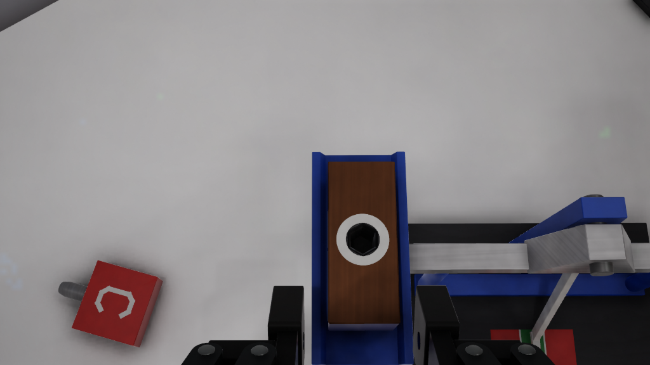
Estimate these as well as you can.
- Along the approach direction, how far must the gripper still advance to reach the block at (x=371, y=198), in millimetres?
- Around 28mm
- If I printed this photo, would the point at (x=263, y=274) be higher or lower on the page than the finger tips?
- Higher
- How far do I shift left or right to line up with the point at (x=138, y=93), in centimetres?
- Left: 8.7cm
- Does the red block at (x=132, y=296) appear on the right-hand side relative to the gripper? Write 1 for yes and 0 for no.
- 0
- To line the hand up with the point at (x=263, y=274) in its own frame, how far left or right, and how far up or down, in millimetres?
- Left: 32mm, then down: 35mm
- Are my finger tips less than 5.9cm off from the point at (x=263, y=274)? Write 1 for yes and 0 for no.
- 0
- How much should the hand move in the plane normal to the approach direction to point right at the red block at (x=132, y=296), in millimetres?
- Left: 79mm, then down: 37mm
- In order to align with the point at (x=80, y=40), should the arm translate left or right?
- Left
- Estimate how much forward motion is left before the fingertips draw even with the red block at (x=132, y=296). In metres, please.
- Around 0.078m
